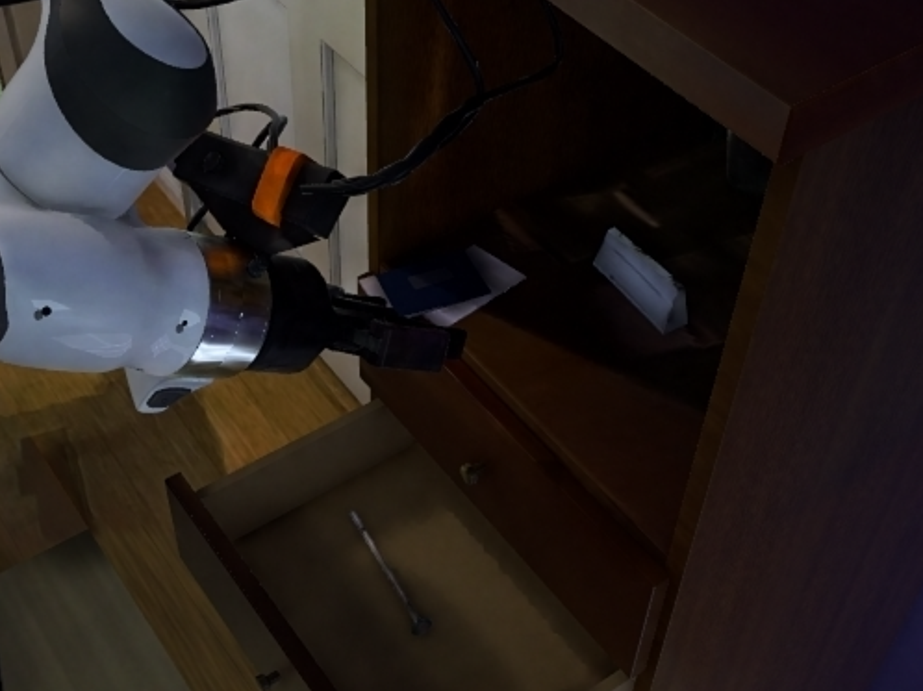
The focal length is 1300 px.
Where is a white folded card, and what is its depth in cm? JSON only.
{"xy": [623, 269], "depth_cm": 102.0}
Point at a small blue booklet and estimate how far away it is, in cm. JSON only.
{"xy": [458, 278], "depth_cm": 102.8}
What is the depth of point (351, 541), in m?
1.137
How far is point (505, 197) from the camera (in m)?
1.092
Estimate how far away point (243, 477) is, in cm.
108.8
